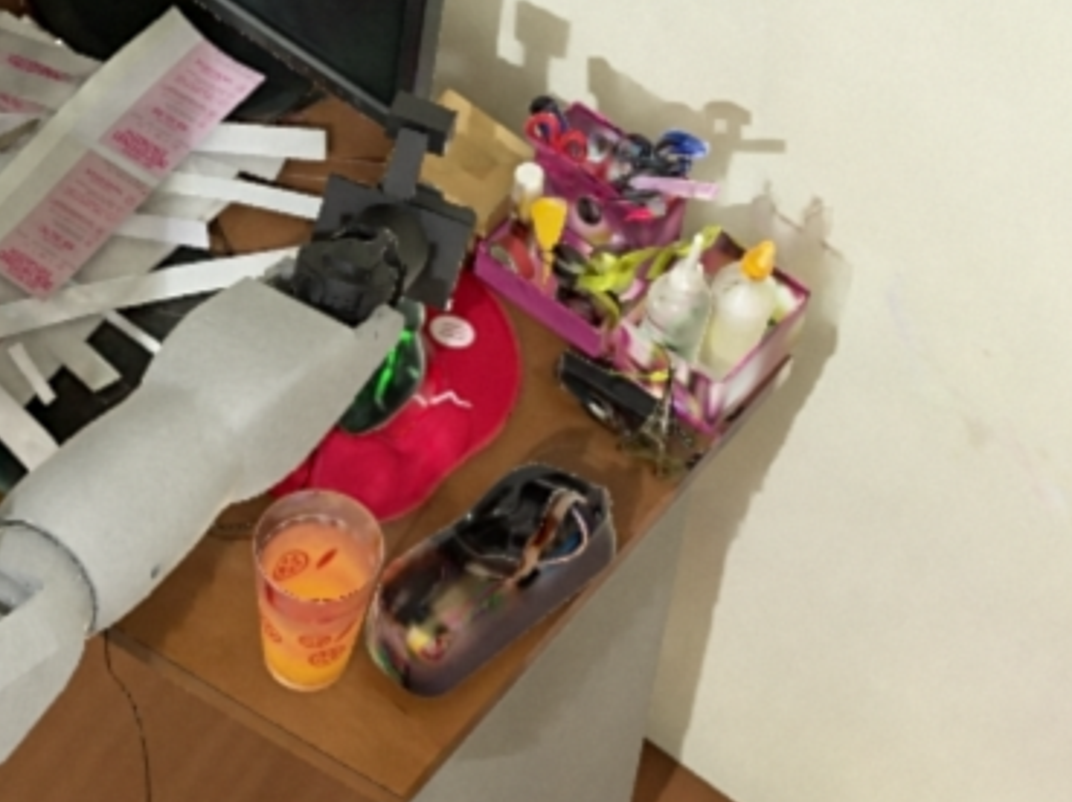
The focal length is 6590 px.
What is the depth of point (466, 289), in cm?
457.7
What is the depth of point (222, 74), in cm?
463.7
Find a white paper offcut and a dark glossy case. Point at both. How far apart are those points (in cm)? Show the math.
White paper offcut: at (27, 312), depth ≈ 450.8 cm
Dark glossy case: at (428, 655), depth ≈ 434.1 cm
Difference in the image plane ≈ 35.3 cm
Depth difference = 450.8 - 434.1 = 16.7 cm
Total distance = √(difference in the image plane² + depth difference²) = √(35.3² + 16.7²) = 39.1 cm
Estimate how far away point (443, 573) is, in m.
4.369
